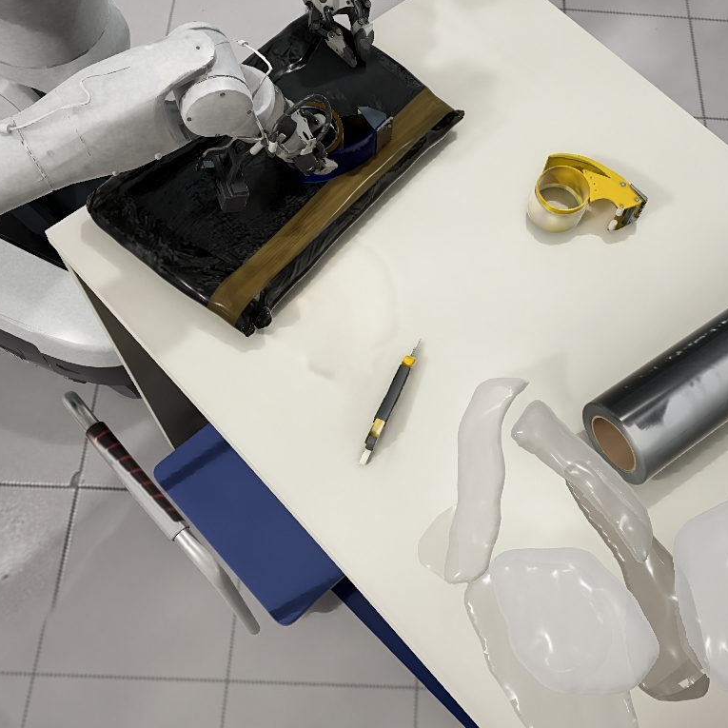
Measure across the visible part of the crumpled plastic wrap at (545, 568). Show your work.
True size ≈ 24.8 cm
Endpoints: (469, 617), (644, 506)
Apparent size = √((644 − 469)² + (617 − 506)²) = 207 px
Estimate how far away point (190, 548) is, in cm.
114.2
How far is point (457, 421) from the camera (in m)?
1.089
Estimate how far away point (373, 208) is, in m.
1.208
